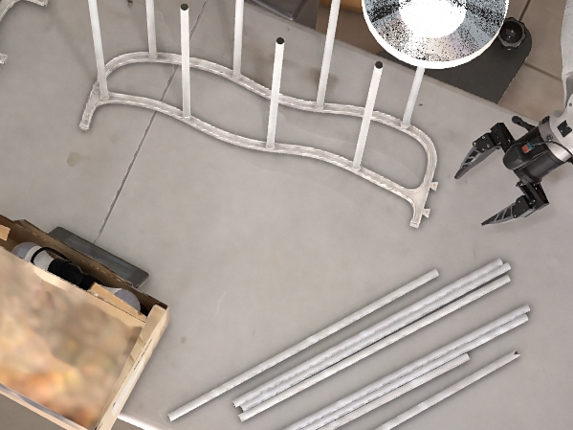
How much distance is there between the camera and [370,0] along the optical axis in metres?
1.663

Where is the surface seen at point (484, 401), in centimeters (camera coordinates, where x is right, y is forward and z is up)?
(31.6, 353.9, -29.8)

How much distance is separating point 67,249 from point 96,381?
0.776 feet

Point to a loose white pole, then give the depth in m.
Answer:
[397, 334], 3.552 m

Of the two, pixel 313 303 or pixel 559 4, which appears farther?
pixel 559 4

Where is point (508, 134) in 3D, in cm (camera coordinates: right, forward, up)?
(34.6, 345.1, 12.5)

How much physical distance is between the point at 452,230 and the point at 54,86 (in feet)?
2.289

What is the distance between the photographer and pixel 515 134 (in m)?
3.664

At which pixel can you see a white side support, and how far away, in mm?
(416,197), 3620 mm

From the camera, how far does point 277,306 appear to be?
356.9 centimetres

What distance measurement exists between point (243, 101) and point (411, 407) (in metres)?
0.579

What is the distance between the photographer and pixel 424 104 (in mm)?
3672

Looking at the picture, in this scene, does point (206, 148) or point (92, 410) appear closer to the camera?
point (92, 410)

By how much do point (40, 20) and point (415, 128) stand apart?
2.128 feet

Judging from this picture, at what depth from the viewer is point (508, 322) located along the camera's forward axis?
3.567 metres

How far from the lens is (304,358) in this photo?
3548 mm

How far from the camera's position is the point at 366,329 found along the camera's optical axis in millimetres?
3554

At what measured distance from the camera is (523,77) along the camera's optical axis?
444.3 centimetres

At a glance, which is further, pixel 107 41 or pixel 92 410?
pixel 107 41
